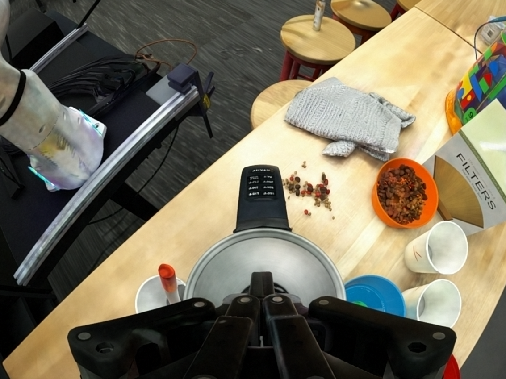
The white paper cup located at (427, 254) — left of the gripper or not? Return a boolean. false
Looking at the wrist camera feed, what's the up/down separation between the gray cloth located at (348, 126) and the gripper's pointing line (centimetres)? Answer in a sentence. To line the gripper up with the gray cloth in its own frame, it must move 15.4 centimetres up.
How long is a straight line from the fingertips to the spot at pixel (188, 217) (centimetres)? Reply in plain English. Straight-line range from the fingertips to the spot at pixel (188, 217): 29.6 centimetres.
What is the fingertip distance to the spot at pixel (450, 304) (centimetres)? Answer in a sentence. Distance from the claw tips to the spot at pixel (450, 304) is estimated at 33.2 centimetres.
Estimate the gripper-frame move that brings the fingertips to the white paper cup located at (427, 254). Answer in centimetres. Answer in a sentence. The fingertips will meet the white paper cup located at (427, 254) after a gripper-frame move of 22.1 centimetres to the right, 4.2 centimetres down and 15.8 centimetres forward.
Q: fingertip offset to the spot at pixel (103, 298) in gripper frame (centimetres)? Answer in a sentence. The hand-frame displacement from the fingertips to the spot at pixel (103, 298) is 26.4 centimetres to the left, 14.0 centimetres down and 21.3 centimetres forward.
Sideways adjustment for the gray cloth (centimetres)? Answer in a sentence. Measured sideways from the fingers, the position of the gray cloth is 15.0 centimetres to the right.
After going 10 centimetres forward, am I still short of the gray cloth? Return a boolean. true
